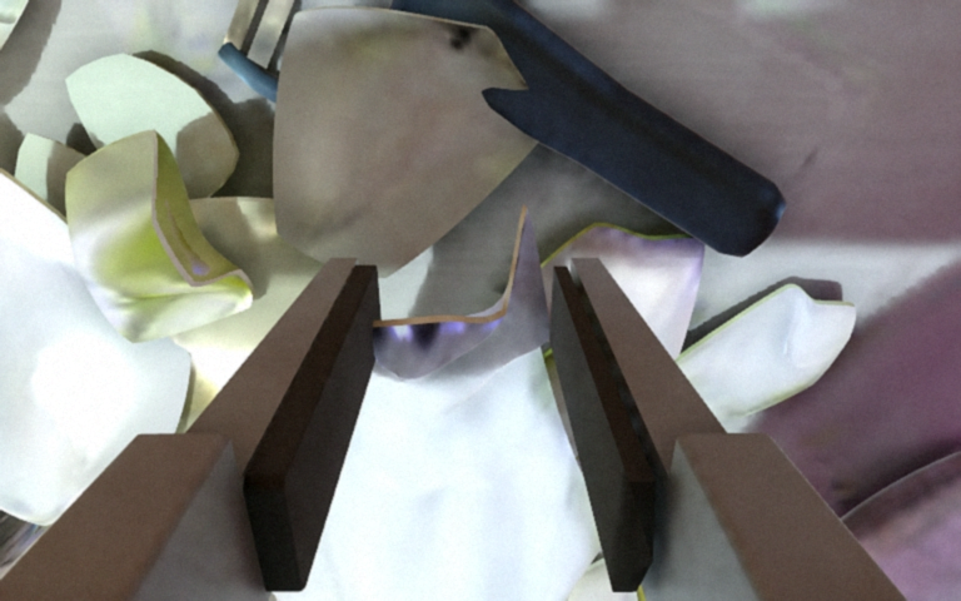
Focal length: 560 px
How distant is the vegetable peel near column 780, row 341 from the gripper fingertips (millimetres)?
~103 millimeters

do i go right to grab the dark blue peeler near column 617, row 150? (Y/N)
Y

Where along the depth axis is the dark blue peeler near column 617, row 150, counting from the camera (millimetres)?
~122 millimeters

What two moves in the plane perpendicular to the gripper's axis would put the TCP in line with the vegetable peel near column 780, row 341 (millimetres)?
82 millimeters right / 36 millimeters down

